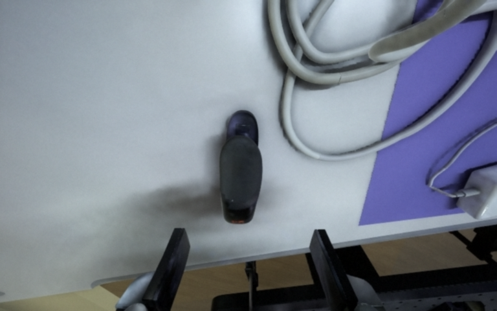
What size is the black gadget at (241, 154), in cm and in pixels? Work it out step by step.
Physical size: about 12.0 cm
Opposite edges: (241, 110), (241, 224)
Size in the image = 224 - 110 = 114 px
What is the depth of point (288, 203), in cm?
23.3
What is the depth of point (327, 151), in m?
0.191
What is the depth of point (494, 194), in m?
0.187
